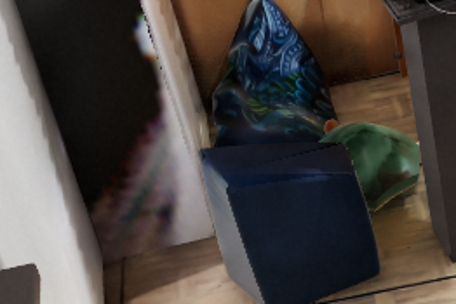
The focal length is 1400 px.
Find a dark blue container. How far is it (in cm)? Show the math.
Location: (274, 211)
Endpoints: (273, 144), (312, 301)
Size in pixels = √((312 − 273)² + (301 − 144)²) = 162 px
Real size ≈ 36.5 cm
Distance = focal length × real size ÷ size in pixels = 1400 × 36.5 ÷ 162 = 315.4 cm
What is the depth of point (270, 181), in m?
2.93
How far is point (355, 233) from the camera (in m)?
3.07
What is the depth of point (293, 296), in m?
3.11
